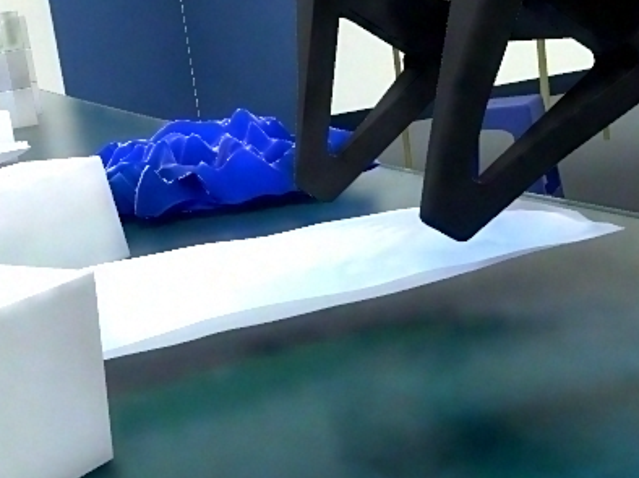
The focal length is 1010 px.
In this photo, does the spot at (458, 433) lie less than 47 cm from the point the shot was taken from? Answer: Yes.
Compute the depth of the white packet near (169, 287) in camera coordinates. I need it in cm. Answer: 26.0
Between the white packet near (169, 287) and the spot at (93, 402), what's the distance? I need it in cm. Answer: 6.1
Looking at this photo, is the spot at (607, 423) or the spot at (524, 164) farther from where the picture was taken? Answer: spot at (524, 164)
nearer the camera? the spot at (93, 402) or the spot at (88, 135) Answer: spot at (93, 402)
